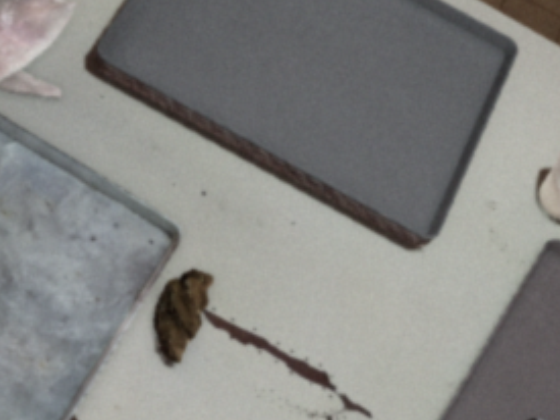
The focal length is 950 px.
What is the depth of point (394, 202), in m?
1.60
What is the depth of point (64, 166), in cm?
155.4
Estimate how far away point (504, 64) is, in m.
1.74
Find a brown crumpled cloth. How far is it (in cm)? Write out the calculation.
Location: (174, 335)
Opposite edges: (164, 356), (193, 269)
Size in the image = sqrt((193 - 164)^2 + (356 - 269)^2) = 92 px
Actual size: about 15.1 cm
Depth = focal length * actual size / size in the image = 950 * 15.1 / 92 = 155.9 cm
